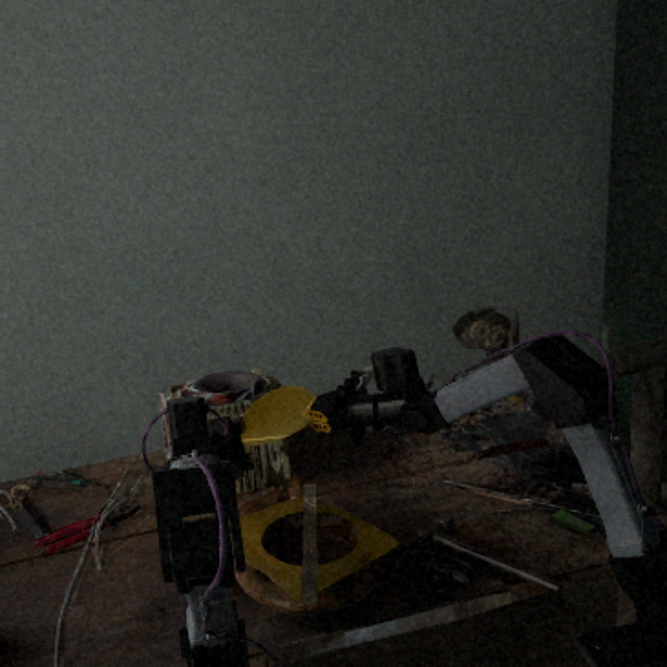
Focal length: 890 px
The distance of the surface at 576,35 from the yellow sheet at 276,567 is about 218cm.
The distance of the surface at 359,388 from the surface at 382,338 is about 142cm.
The distance of the surface at 19,293 from the surface at 660,549 is about 187cm.
The distance of the surface at 583,121 from the surface at 50,269 is about 177cm.
The surface at 660,549 is at a depth of 126cm.
From where the picture was taken, the surface at 583,121 is about 299cm away.
